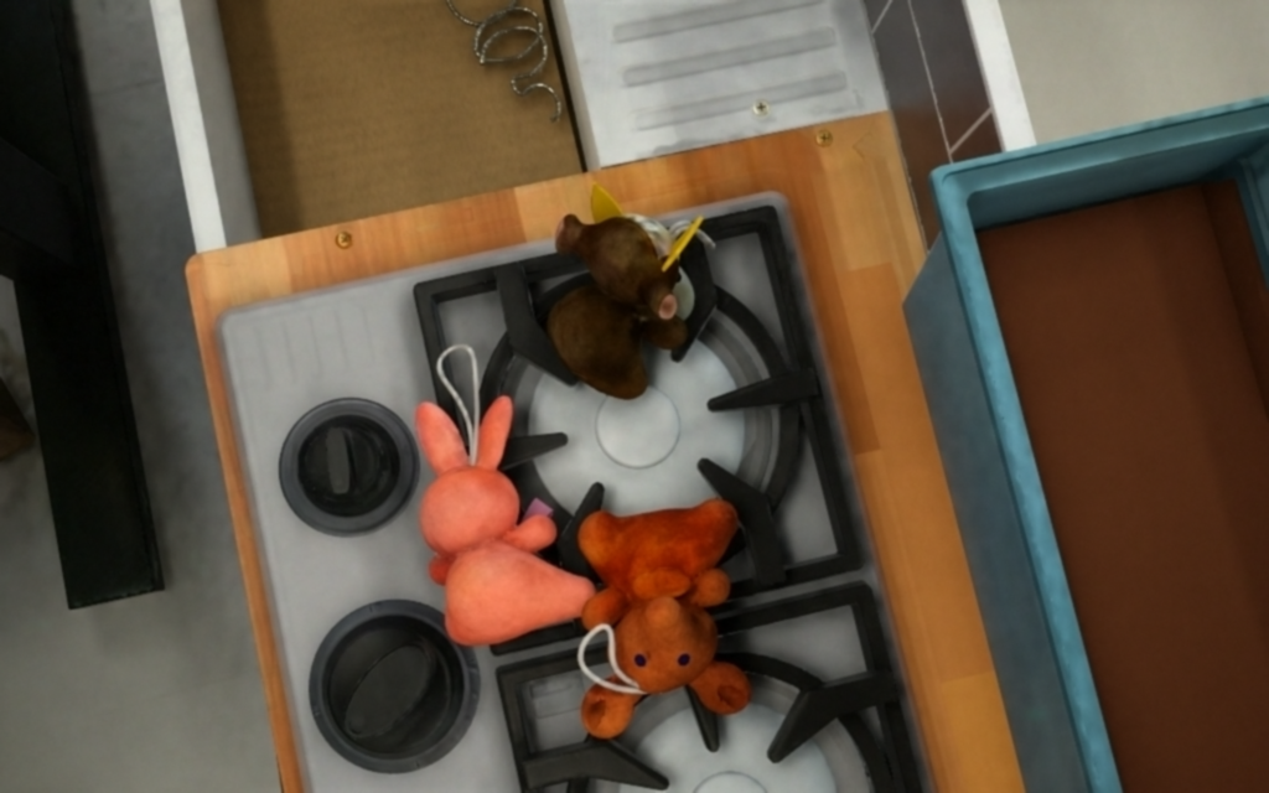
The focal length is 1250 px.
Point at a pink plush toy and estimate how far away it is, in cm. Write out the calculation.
Pixel: (485, 569)
Endpoints: (427, 401), (530, 630)
Span in pixels = sqrt((530 - 427)^2 + (630 - 401)^2) = 251 px
Actual span: about 8.6 cm
Depth = focal length * actual span / span in pixels = 1250 * 8.6 / 251 = 42.8 cm
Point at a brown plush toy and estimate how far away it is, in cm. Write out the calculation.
Pixel: (605, 358)
Endpoints: (587, 385), (644, 215)
Span in pixels = sqrt((644 - 587)^2 + (385 - 215)^2) = 179 px
Actual span: about 6.2 cm
Depth = focal length * actual span / span in pixels = 1250 * 6.2 / 179 = 43.3 cm
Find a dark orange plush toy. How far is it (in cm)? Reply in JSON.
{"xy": [687, 545], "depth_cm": 40.6}
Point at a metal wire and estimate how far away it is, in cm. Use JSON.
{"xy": [513, 79], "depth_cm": 58.2}
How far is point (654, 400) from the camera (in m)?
0.45
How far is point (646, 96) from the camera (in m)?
0.49
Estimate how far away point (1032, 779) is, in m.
0.40
